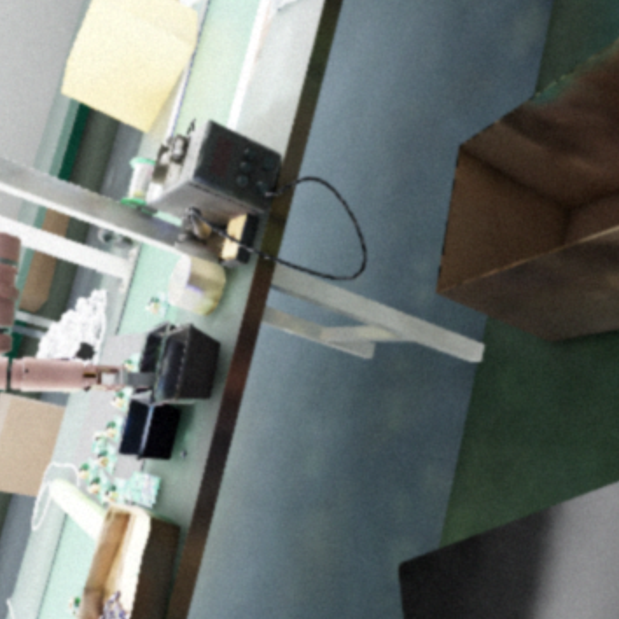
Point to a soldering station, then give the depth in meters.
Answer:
[196,170], 0.925 meters

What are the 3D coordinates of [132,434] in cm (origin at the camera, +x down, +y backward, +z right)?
(20.4, -108.8, -29.0)

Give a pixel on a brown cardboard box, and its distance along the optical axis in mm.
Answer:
[132,532], 1060 mm

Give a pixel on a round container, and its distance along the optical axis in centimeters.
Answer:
[193, 275], 102.0 centimeters

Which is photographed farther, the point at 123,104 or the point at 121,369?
the point at 123,104

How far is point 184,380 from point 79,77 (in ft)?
3.437

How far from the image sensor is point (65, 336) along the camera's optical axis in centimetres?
156.7

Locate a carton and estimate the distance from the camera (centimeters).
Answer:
(556,229), 140.4 centimeters

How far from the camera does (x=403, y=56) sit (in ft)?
7.313

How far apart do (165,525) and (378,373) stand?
1.000 metres

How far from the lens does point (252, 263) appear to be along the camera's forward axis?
98.1cm

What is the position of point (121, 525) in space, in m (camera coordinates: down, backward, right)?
(0.352, -1.077, -0.307)

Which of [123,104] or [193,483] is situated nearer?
[193,483]

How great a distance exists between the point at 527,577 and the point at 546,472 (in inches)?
16.96

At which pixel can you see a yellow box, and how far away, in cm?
(126, 32), 158.9 cm

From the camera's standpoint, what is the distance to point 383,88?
2273 millimetres

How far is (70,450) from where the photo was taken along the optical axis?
60.52 inches

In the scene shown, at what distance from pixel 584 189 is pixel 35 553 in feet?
4.730

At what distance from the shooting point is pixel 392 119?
7.103 ft

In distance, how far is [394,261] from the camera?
6.301 feet

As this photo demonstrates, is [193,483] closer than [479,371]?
Yes

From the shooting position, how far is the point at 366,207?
2138 mm
